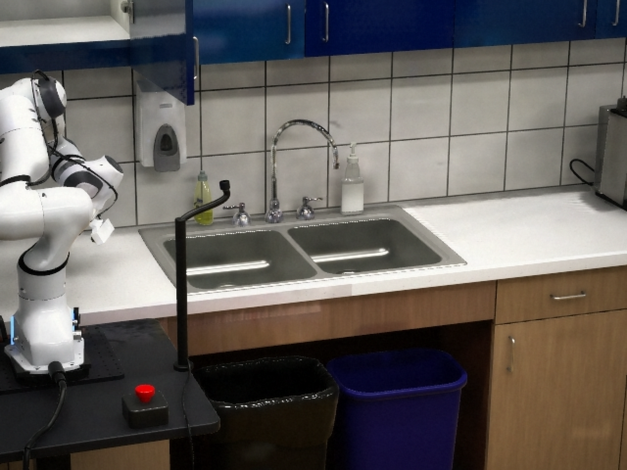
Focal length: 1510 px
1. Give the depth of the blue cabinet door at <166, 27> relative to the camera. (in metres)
Roughly 3.70 meters
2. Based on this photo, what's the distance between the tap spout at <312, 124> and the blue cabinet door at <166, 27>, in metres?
Roughly 0.82 meters
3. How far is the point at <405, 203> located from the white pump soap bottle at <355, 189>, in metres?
Roughly 0.23 meters
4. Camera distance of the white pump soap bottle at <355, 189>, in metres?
Roughly 4.61 meters
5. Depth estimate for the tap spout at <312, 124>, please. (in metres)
Roughly 4.42 meters
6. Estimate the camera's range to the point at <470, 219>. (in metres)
Roughly 4.62 meters
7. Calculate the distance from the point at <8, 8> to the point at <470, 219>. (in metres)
Roughly 1.52 meters
